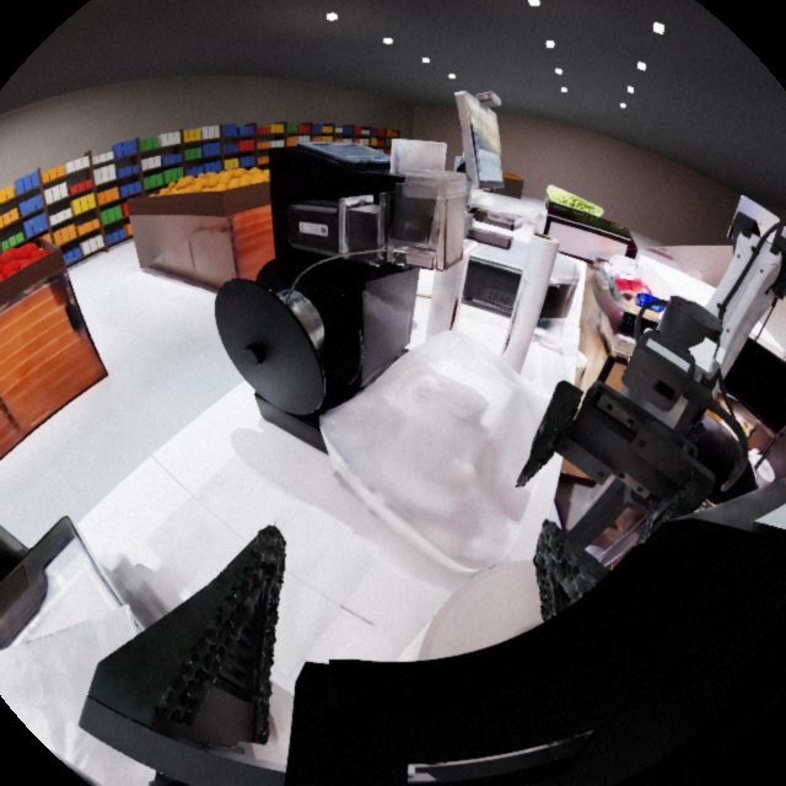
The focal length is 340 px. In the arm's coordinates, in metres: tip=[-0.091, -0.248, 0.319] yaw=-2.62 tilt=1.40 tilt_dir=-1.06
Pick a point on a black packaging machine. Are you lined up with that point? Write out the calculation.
Black packaging machine: at (322, 224)
Where the gripper would land, going straight down: (383, 645)
Error right in the image ≈ -0.078 m
Error up in the image ≈ 0.293 m
Image right, in the arm's axes = (cos(yaw), sin(yaw)) = (cos(-2.62), sin(-2.62)) = (-0.867, -0.498)
Image up, in the arm's axes = (-sin(yaw), cos(yaw)) = (0.498, -0.867)
Move = error right × image right + error up × image up = -0.078 × (-0.867, -0.498) + 0.293 × (0.498, -0.867) = (0.214, -0.215) m
Goal = tip + move = (-0.091, -0.248) + (0.214, -0.215) = (0.123, -0.463) m
Distance to move = √(0.214² + (-0.215)²) = 0.303 m
Lined up (within 0.02 m)? 0.303 ≥ 0.02, so no
